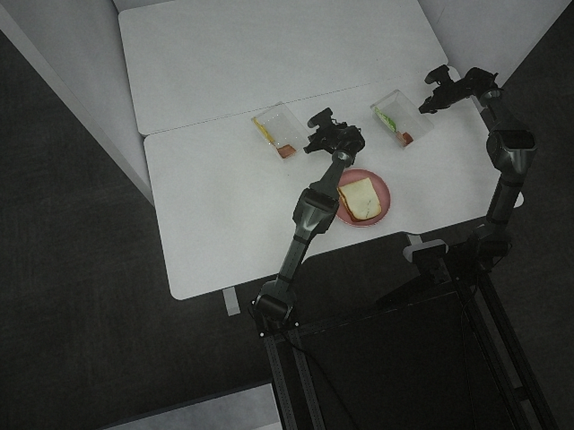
<question>Tell me the distance between the camera and pixel 234,370.
A. 182 centimetres B. 92 centimetres C. 129 centimetres</question>
<answer>A.</answer>
<question>Is the clear box at pixel 298,134 in front of pixel 145,215, as seen from the camera?
A. Yes B. No</question>
<answer>A.</answer>
<question>What's the depth to the bread slice at pixel 370,207?
A. 125 centimetres B. 500 centimetres C. 315 centimetres D. 199 centimetres</question>
<answer>A.</answer>
<question>From where this photo was taken, how far away is pixel 53,58?
A. 27 centimetres B. 16 centimetres C. 77 centimetres D. 46 centimetres</question>
<answer>C.</answer>
<question>Would pixel 203,393 be farther from the viewpoint than pixel 436,144?
A. Yes B. No</question>
<answer>A.</answer>
